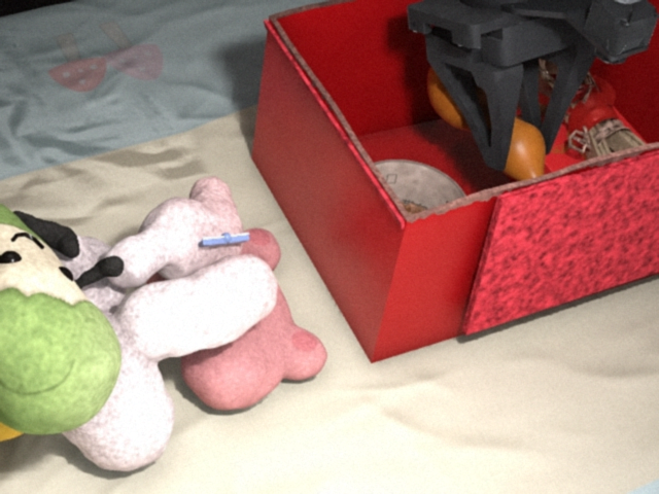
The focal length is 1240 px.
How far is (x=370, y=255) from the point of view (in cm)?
67.9

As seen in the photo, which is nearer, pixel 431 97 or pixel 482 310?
pixel 482 310

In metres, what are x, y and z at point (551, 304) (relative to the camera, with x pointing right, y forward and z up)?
(0.131, 0.734, -0.034)

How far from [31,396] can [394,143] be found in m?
0.36

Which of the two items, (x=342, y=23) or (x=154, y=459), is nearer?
(x=154, y=459)

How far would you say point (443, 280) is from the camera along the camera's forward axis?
0.69 metres

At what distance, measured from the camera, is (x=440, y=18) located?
0.68 m

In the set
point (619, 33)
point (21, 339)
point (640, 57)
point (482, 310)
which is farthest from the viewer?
point (640, 57)

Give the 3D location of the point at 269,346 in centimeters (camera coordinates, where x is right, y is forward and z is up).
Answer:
(-3.3, 67.7, -5.4)

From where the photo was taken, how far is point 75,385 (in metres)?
0.56

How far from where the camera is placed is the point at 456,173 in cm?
83.1

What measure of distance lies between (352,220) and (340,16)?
0.14 m

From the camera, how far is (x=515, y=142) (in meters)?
0.73

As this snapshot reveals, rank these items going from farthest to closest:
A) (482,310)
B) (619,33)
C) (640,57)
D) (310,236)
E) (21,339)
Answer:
(640,57), (310,236), (482,310), (619,33), (21,339)

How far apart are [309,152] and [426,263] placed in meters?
0.11

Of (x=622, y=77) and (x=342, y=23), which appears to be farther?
(x=622, y=77)

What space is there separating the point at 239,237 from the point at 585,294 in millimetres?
219

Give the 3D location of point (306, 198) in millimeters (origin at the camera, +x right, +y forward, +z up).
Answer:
(-14, 747, 29)

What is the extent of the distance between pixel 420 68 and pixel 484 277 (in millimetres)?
195

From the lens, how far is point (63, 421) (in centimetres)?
57.1

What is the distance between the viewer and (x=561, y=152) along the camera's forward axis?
797 millimetres

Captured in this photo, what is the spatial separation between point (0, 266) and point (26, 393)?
0.06 m

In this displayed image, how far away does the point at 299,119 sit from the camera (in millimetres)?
728
